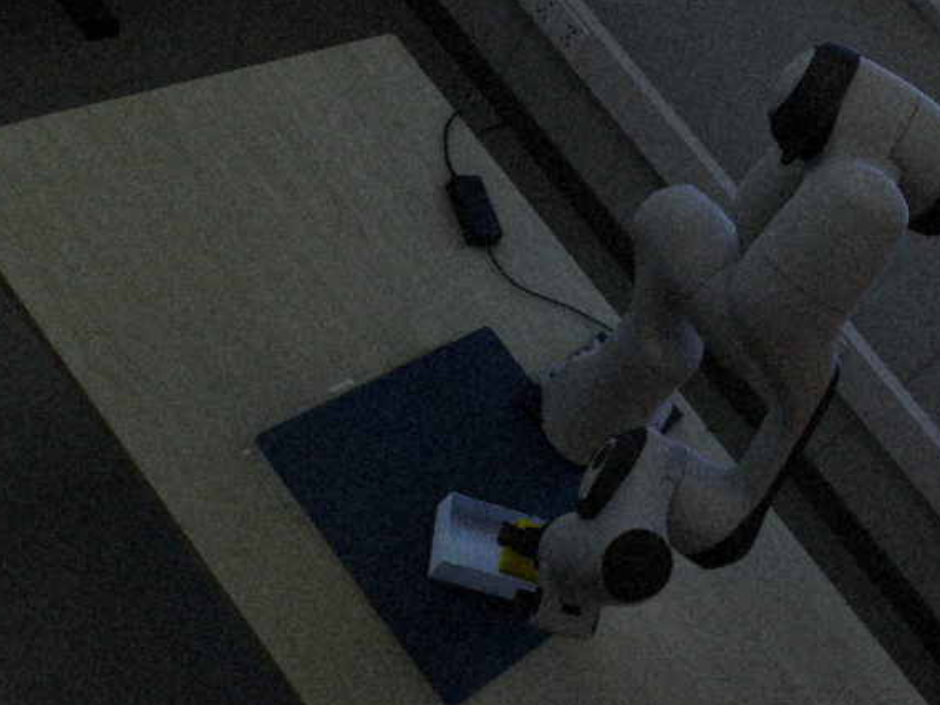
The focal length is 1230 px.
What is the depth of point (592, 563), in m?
1.147
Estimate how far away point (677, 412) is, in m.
1.764
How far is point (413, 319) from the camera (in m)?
1.650
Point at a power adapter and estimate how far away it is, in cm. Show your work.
Position in the image: (478, 203)
Endpoints: (459, 174), (487, 245)
Size in pixels = √((487 − 459)² + (245 − 174)²) = 76 px
Actual size ≈ 11.5 cm
Distance = focal length × actual size ÷ size in pixels = 1230 × 11.5 ÷ 76 = 186.1 cm
